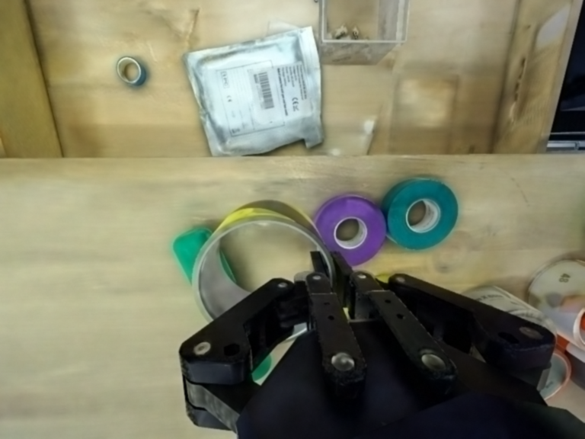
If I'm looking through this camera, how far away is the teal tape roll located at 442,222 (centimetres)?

~24.1 cm

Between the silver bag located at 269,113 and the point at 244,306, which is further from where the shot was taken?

The silver bag located at 269,113

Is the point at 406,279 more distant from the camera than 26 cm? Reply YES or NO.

NO

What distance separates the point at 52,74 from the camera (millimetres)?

~338 mm

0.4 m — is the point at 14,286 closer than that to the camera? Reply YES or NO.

YES

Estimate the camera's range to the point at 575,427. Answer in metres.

~0.036 m

